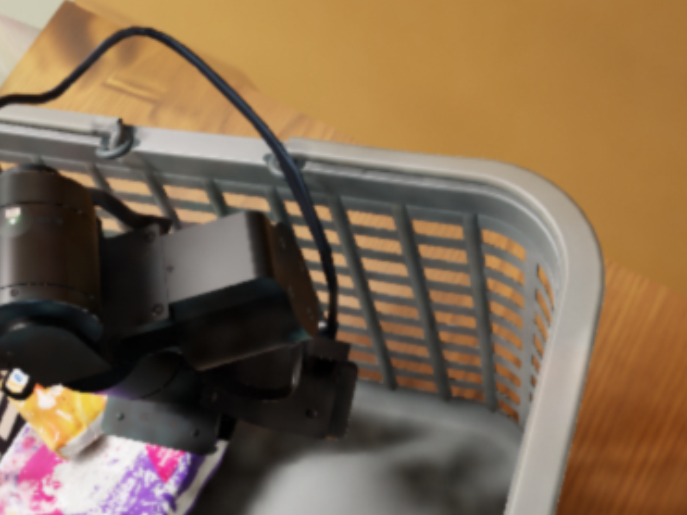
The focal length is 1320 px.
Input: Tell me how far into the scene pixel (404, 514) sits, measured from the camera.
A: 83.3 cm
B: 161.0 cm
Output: A
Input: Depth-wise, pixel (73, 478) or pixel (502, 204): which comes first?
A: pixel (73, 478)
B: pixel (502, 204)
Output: B
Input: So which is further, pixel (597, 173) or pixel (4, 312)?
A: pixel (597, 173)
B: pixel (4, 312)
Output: A
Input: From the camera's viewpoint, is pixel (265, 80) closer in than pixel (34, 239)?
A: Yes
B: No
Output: B
